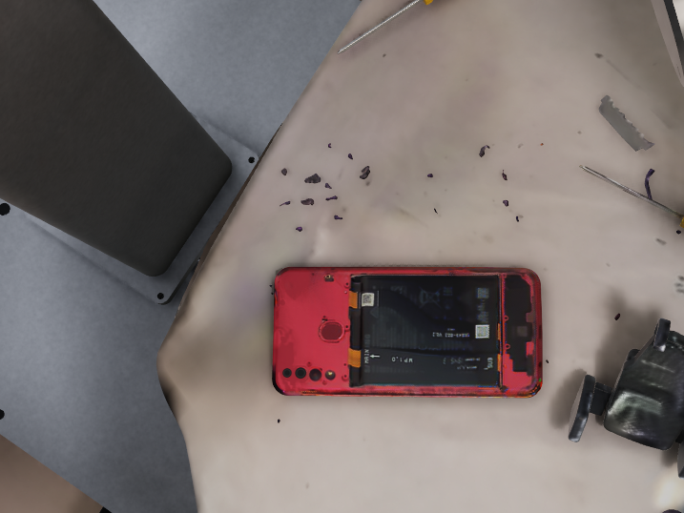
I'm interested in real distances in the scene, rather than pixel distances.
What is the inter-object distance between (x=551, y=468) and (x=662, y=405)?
0.263ft

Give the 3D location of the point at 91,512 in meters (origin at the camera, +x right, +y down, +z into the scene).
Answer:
(-0.308, 0.315, 1.476)

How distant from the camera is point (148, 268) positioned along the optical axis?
111.7cm

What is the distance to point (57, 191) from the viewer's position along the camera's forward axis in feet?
2.782

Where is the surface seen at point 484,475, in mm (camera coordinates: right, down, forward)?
(87, 134, 725)

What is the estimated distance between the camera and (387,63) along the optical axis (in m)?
0.774

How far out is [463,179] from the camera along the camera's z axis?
2.480 feet

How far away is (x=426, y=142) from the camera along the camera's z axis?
0.762 m

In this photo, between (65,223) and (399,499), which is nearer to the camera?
(399,499)

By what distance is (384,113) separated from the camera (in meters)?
0.769

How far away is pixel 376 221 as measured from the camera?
2.487ft

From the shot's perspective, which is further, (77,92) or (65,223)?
(65,223)

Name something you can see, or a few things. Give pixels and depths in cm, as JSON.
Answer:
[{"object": "red phone", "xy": [419, 336], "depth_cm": 73.4}, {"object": "black phone holder", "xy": [644, 398], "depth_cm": 68.8}, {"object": "grey jagged blade", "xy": [608, 107], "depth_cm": 75.0}]

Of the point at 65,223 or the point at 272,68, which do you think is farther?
the point at 272,68

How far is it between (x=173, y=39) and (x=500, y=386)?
63.0cm

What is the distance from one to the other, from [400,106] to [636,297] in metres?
0.193

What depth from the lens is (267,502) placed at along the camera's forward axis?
2.420 feet

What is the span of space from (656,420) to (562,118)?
7.85 inches
